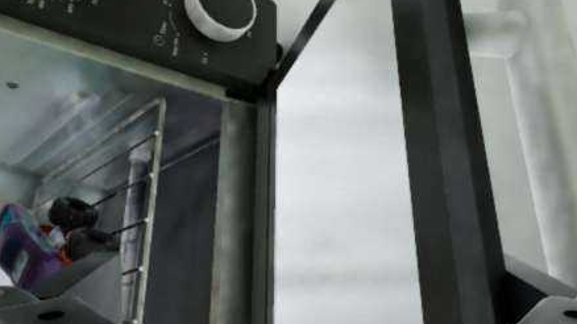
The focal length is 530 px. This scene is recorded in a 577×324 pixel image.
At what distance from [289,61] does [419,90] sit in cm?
13.4

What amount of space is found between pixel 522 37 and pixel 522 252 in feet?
0.305

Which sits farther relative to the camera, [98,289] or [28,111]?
[28,111]

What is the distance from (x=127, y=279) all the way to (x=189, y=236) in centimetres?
4.9

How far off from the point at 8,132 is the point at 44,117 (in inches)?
1.55

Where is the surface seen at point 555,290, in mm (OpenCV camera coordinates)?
(48, 23, 96)

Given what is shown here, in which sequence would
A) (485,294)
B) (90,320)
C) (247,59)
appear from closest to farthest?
(90,320) → (485,294) → (247,59)

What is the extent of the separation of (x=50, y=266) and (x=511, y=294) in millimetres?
219

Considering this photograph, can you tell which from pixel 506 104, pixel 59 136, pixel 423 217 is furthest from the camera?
pixel 59 136

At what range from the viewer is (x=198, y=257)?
0.328 m

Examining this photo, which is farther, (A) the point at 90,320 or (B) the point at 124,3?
(B) the point at 124,3

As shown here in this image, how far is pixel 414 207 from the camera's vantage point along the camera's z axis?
0.140 metres

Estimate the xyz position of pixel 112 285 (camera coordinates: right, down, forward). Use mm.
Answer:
(-40, 28, 121)

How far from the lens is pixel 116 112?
32.4 centimetres

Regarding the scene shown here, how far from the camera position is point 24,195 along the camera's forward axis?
0.412 m

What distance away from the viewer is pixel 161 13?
287 mm

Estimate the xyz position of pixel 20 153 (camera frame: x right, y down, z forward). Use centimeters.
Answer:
(-19.1, -0.6, 37.2)

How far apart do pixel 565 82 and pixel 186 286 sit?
0.834ft

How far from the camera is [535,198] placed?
0.143 meters

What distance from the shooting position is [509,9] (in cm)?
15.8

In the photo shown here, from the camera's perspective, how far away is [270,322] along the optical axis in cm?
24.3

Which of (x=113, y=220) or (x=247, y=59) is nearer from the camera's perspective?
(x=247, y=59)

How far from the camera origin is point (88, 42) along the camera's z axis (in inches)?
10.54
